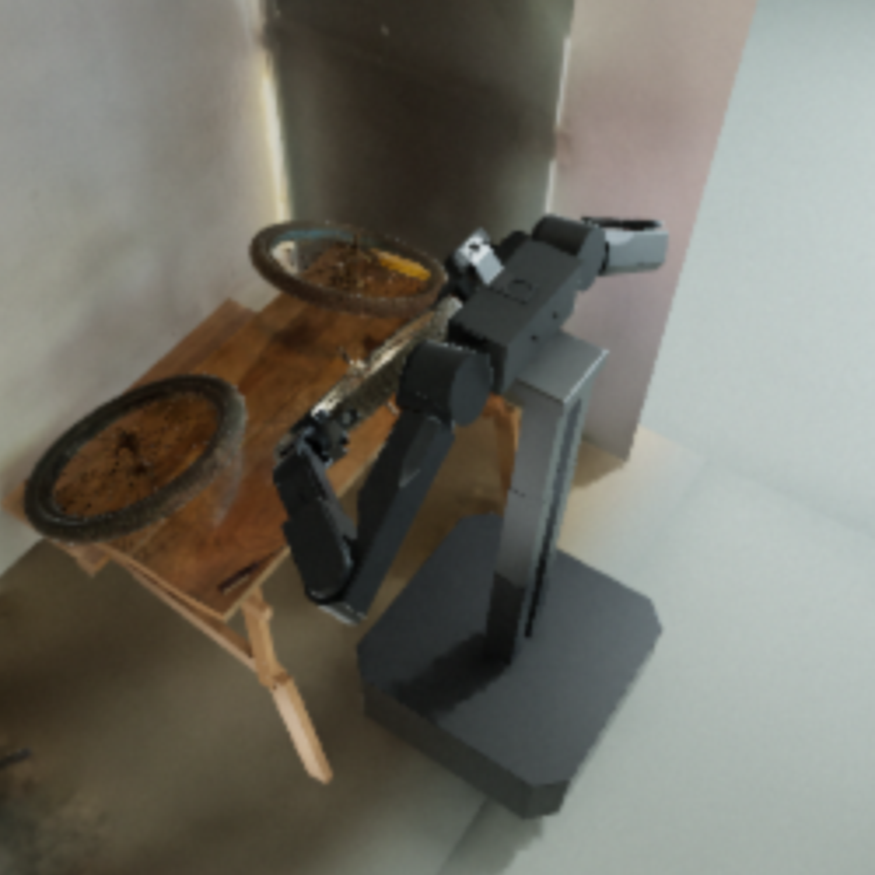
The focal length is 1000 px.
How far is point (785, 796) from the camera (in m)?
2.523
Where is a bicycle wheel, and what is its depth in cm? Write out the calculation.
Location: (43, 502)
Opposite edges: (24, 515), (244, 405)
Span in the image = √((244 − 24)² + (515 − 405)²) = 246 px
True span ≈ 49.6 cm
Distance from the camera = focal length × true span / span in the image = 1000 × 49.6 / 246 = 201.6 cm
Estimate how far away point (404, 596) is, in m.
2.557
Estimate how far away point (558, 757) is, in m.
2.308
